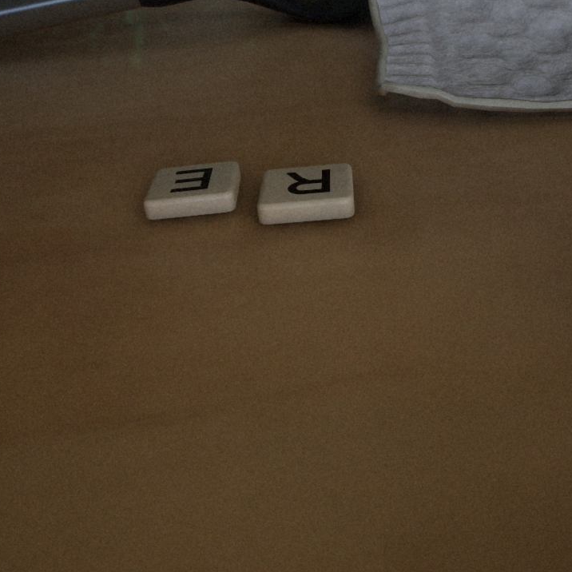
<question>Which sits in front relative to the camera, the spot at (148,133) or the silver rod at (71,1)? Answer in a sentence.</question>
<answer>The spot at (148,133) is closer to the camera.</answer>
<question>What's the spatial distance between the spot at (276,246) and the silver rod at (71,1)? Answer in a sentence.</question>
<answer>It's about 8.4 inches.</answer>
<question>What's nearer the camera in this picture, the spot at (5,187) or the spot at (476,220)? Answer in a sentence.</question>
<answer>The spot at (476,220) is nearer the lens.</answer>
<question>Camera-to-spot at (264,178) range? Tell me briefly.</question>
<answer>About 5.8 inches.</answer>
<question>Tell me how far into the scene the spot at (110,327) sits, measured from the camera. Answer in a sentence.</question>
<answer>It's 4.5 inches away.</answer>
